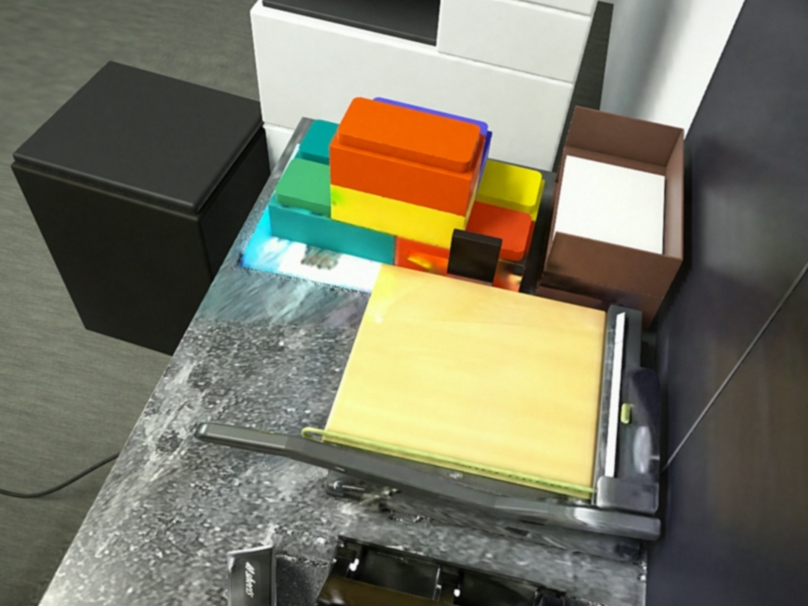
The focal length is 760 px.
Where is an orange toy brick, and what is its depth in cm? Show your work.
Location: (371, 130)
Opposite edges: (333, 137), (479, 172)
Size in the image = sqrt((479 - 333)**2 + (172 - 137)**2) = 150 px
Physical size ~ 18.9 cm
Depth = focal length * physical size / size in the image = 760 * 18.9 / 150 = 95.8 cm
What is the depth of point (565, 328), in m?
1.002
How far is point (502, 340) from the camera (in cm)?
97.8
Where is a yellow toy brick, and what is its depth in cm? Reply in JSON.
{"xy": [427, 228], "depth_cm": 102.7}
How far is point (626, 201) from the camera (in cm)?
111.0
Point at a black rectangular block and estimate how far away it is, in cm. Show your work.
Location: (474, 248)
Opposite edges: (449, 252), (497, 262)
Size in the image = sqrt((497 - 449)**2 + (262 - 252)**2) = 49 px
Physical size ~ 6.6 cm
Depth = focal length * physical size / size in the image = 760 * 6.6 / 49 = 102.4 cm
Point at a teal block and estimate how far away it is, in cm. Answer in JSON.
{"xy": [302, 223], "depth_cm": 107.3}
